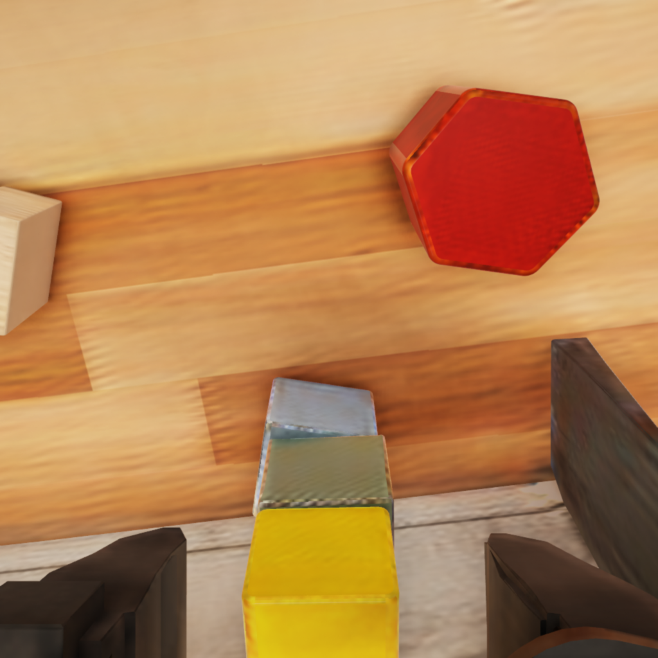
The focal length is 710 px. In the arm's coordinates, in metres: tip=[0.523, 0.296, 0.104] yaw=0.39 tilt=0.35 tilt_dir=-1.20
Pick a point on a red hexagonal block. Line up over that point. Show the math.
Red hexagonal block: at (488, 159)
Going straight down, the gripper lands at: (334, 502)
Offset right in the image ≈ 0.032 m
Offset up in the image ≈ 0.071 m
Image right, in the arm's axes = (cos(yaw), sin(yaw)) = (cos(0.39), sin(0.39)) = (0.925, 0.380)
Image up, in the arm's axes = (-sin(yaw), cos(yaw)) = (-0.380, 0.925)
Move = offset right × image right + offset up × image up = 0.032 × (0.925, 0.380) + 0.071 × (-0.380, 0.925) = (0.003, 0.078) m
Goal = tip + move = (0.523, 0.296) + (0.003, 0.078) = (0.526, 0.374) m
Length of the move = √(0.003² + 0.078²) = 0.078 m
Lined up already (within 0.02 m)? 0.078 ≥ 0.02, so no
